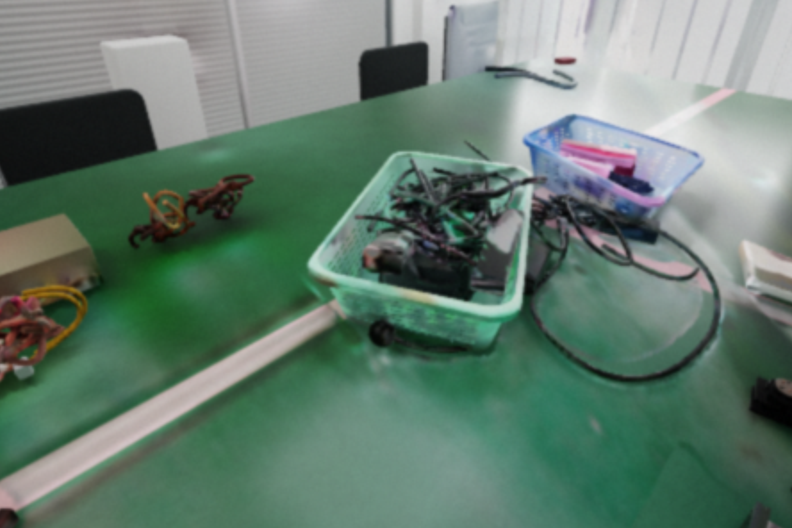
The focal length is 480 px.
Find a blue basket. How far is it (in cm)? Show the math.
Position in the image: (687, 156)
Edges: (522, 140), (675, 191)
Apparent span = sqrt((675 - 522)^2 + (191 - 140)^2) = 161 px
Physical span: about 32.4 cm
Depth = focal length * physical span / apparent span = 480 * 32.4 / 161 = 96.6 cm
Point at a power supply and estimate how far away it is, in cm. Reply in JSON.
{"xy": [40, 270], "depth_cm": 67.4}
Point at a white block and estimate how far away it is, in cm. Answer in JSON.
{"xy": [776, 279], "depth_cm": 73.1}
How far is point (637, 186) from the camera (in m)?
0.989
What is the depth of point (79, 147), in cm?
146.4
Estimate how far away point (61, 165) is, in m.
1.449
